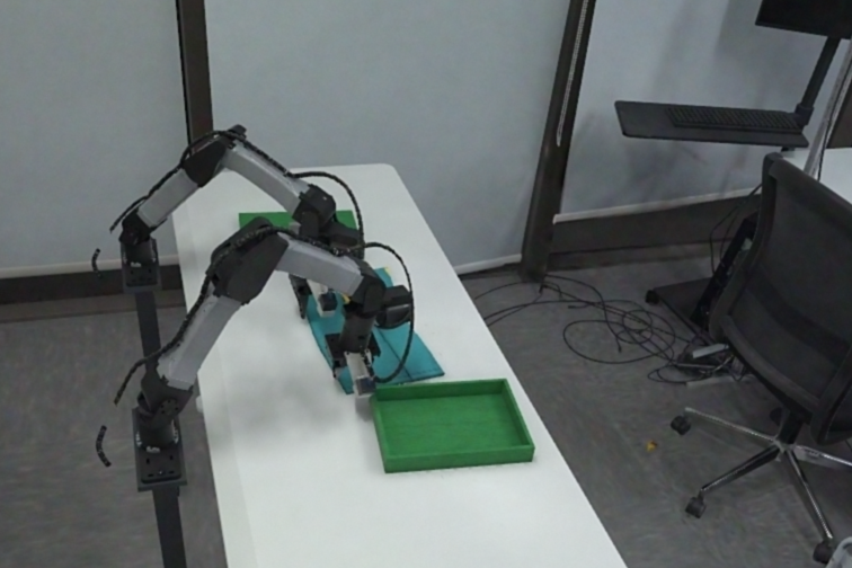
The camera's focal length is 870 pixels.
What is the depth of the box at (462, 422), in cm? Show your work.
Physical span ≈ 29.4 cm
Edge pixels: (375, 430), (522, 418)
Apparent span = √((522 − 375)² + (430 − 418)²) = 147 px
Distance = focal length × physical span / apparent span = 870 × 29.4 / 147 = 174.0 cm
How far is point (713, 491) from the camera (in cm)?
273.8
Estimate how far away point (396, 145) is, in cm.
300.2
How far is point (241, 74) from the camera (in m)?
2.642
